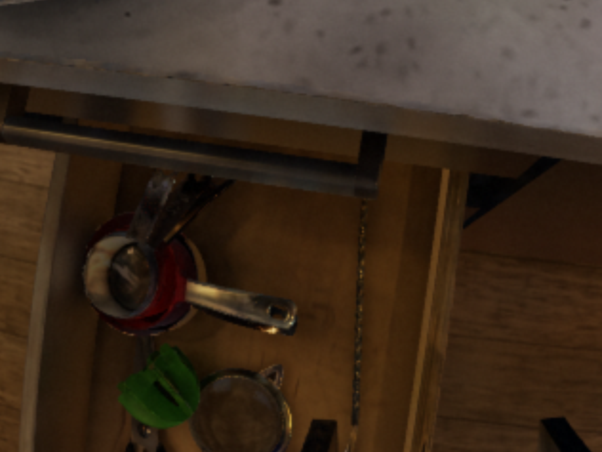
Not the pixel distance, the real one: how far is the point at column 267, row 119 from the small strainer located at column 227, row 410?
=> ~24.0 cm
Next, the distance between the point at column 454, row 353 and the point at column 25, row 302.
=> ~75.9 cm
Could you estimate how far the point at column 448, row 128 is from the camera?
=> ~19.2 cm
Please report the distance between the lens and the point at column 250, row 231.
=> ~49.6 cm
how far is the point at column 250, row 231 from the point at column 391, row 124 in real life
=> ~30.5 cm
